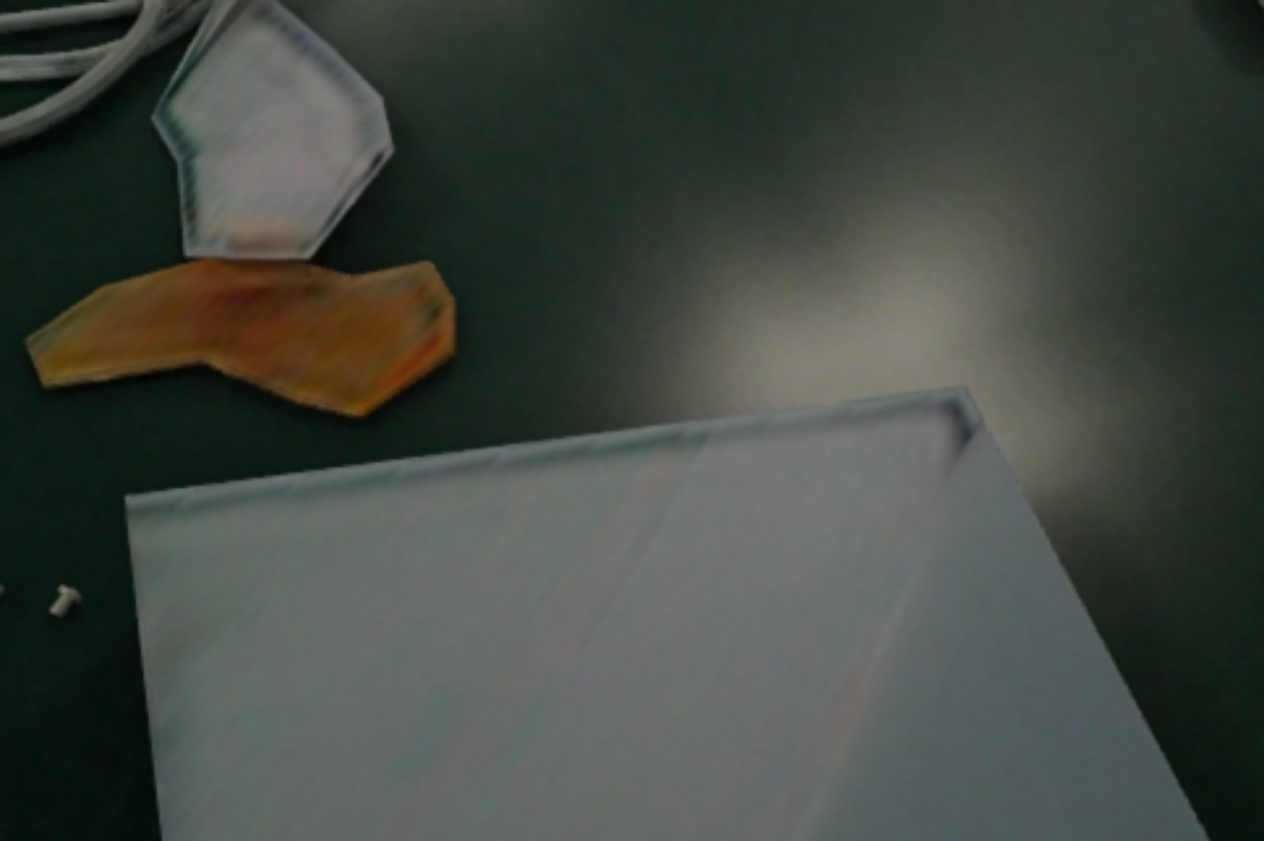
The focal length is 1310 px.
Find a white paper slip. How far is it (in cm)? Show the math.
Pixel: (241, 171)
Endpoints: (154, 123), (354, 73)
Size in the image = √((354 - 154)² + (123 - 73)²) = 206 px
Physical size ≈ 4.9 cm
Distance from the camera = focal length × physical size / size in the image = 1310 × 4.9 / 206 = 31.2 cm
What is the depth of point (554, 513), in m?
0.212
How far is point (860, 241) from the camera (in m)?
0.317
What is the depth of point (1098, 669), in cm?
21.1
